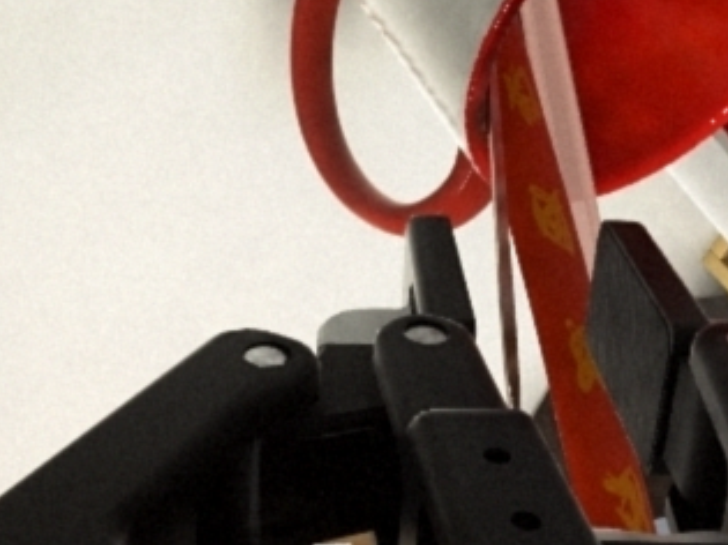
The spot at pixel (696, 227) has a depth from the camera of 54.3 centimeters.
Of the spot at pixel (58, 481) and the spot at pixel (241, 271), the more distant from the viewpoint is the spot at pixel (241, 271).
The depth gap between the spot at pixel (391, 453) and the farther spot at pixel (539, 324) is 7.6 centimeters.
